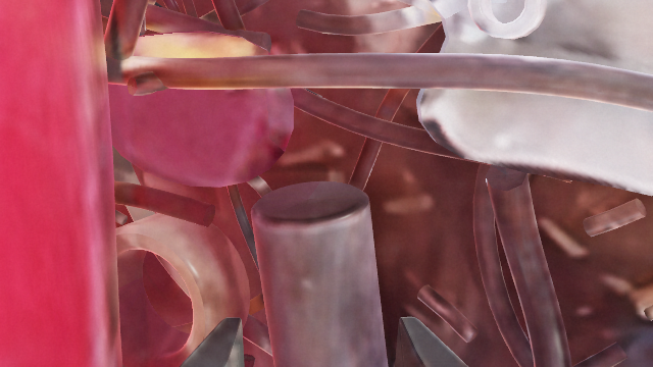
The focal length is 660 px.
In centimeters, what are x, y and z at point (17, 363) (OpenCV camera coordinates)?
(-2.8, 1.6, 6.1)

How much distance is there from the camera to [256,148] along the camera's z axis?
11.7cm

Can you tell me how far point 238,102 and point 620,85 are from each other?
6.2cm

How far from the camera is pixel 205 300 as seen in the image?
0.128m

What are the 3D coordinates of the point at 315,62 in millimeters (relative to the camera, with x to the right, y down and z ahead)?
(-1, -15, 84)

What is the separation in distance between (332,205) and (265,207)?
13mm

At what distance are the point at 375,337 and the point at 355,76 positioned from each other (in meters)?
0.059

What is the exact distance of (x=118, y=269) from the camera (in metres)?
0.142

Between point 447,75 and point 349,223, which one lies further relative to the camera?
point 349,223

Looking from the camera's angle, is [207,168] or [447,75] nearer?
[447,75]

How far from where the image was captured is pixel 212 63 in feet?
0.295

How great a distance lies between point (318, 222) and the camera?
0.379 ft

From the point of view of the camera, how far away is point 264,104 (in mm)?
114

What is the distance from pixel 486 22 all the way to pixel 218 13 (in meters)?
0.055

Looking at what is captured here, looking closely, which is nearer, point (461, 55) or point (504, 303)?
point (461, 55)

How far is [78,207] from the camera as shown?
0.225 ft

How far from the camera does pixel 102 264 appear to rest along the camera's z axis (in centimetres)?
7.7
